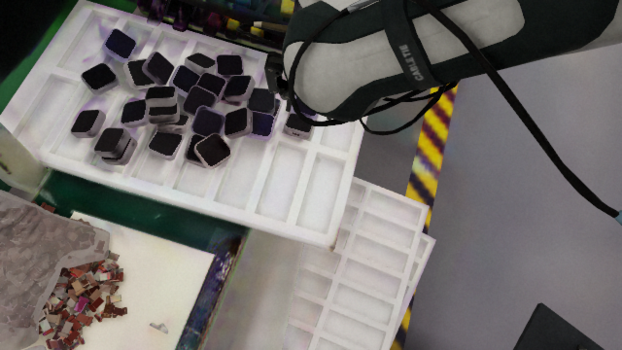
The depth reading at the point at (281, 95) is 65.0 cm.
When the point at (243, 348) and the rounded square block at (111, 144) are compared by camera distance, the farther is the point at (243, 348).
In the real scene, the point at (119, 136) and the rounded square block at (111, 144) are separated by 1.7 cm, point to point.
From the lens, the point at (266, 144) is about 77.9 cm away.
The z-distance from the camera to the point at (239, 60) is 80.8 cm.
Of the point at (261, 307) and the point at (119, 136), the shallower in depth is the point at (119, 136).
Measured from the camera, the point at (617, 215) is 23.9 cm away.
